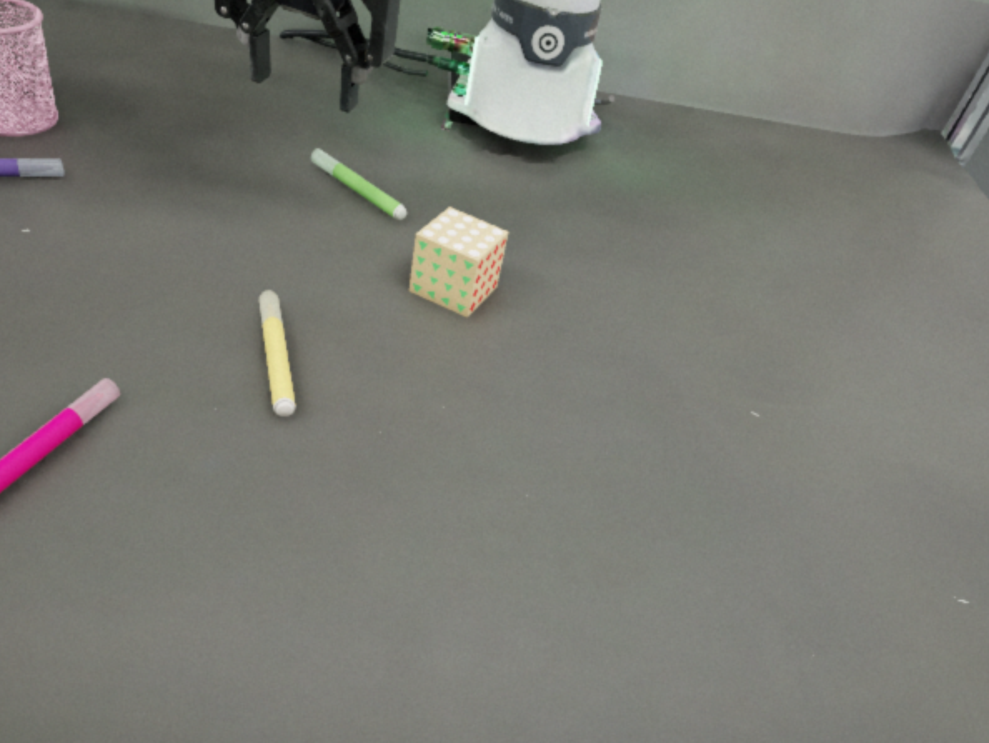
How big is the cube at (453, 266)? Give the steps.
Real size ≈ 8.2 cm
Edges: (438, 304), (474, 218)
Apparent size = sqrt((474 - 438)^2 + (304 - 218)^2) = 93 px
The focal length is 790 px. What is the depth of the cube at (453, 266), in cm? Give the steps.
Distance = focal length * real size / apparent size = 790 * 8.2 / 93 = 69.7 cm
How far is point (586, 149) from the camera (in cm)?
98.9
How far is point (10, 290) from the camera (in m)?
0.609
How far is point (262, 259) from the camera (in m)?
0.699
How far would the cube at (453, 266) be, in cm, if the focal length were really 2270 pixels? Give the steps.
Distance = focal length * real size / apparent size = 2270 * 8.2 / 93 = 200.2 cm
